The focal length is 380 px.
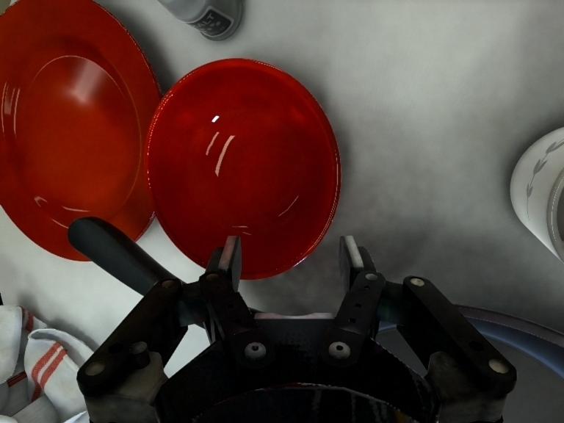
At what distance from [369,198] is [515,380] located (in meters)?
0.196

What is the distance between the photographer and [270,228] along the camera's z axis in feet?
1.055

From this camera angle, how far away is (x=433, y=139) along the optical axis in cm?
27.4

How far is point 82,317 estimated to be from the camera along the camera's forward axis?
0.450 m

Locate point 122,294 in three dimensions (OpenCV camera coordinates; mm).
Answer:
(-178, 92, 419)

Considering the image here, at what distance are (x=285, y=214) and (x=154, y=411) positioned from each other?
0.217m

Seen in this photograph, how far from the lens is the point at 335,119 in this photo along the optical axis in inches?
11.73

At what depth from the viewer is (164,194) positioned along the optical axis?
1.035ft

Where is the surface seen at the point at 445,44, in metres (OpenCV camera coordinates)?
(0.113, -0.116, 0.261)

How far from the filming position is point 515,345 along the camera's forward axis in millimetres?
273

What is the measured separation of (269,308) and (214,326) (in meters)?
0.215

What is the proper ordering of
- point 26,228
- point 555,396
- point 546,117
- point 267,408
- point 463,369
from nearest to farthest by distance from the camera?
point 267,408 → point 463,369 → point 546,117 → point 555,396 → point 26,228

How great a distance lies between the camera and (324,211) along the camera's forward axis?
270mm

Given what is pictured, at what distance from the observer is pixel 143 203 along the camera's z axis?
0.347 m

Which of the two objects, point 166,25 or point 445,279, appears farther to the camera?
point 166,25

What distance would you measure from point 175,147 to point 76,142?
14.2 centimetres

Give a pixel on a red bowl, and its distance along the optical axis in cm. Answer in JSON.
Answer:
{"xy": [274, 154], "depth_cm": 31.7}

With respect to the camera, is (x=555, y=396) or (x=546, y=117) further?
(x=555, y=396)
